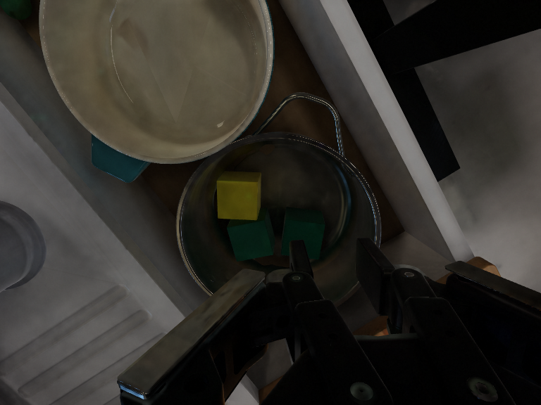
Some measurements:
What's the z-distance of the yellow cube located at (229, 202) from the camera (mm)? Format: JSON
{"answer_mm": 234}
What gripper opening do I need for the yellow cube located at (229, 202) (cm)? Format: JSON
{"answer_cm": 3.3}
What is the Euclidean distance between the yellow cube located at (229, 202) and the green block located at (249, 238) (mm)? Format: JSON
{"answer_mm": 32}
